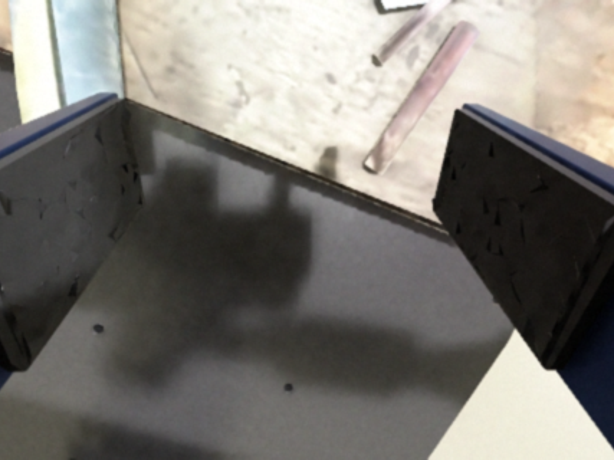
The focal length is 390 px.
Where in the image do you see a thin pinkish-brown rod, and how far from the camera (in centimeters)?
[436, 5], 15.5 centimeters

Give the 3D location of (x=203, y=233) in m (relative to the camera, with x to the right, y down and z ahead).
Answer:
(-0.083, 0.003, 0.307)

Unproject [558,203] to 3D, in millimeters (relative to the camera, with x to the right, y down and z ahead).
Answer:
(34, -4, 52)

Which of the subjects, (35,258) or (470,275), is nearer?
(35,258)

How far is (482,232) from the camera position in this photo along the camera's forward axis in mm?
73

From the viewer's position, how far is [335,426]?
380 mm

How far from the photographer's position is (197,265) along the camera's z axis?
31.6 cm

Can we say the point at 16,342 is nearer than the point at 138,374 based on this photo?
Yes

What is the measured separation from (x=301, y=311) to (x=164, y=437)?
0.191m

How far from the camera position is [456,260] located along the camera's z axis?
0.327 metres

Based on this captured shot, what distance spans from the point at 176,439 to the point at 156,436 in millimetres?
19

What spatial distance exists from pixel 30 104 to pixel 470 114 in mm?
174

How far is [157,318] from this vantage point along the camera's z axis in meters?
0.330

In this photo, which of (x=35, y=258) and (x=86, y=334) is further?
(x=86, y=334)

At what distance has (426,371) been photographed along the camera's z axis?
363 millimetres

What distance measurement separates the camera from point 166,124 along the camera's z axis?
10.97 inches

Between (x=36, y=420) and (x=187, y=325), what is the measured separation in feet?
0.588

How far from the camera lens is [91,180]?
2.64 inches
